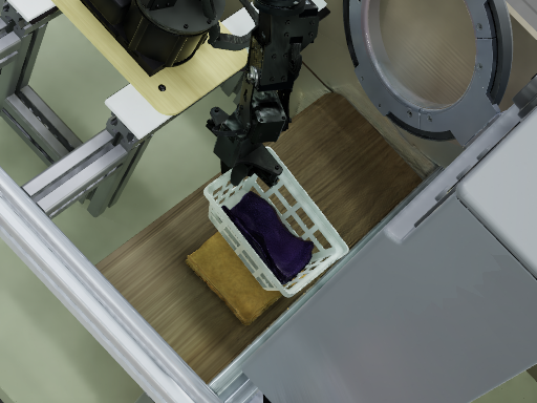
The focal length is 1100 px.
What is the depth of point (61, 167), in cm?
116.0
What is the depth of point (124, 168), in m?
1.238
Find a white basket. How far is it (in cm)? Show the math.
Location: (338, 252)
Opposite edges: (235, 252), (308, 195)
Apparent size = sqrt((308 - 235)^2 + (252 - 195)^2) = 93 px
Actual size ≈ 10.0 cm
Distance from the camera = focal length * actual size / apparent size = 1100 * 10.0 / 93 = 118.3 cm
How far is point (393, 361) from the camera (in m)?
0.939
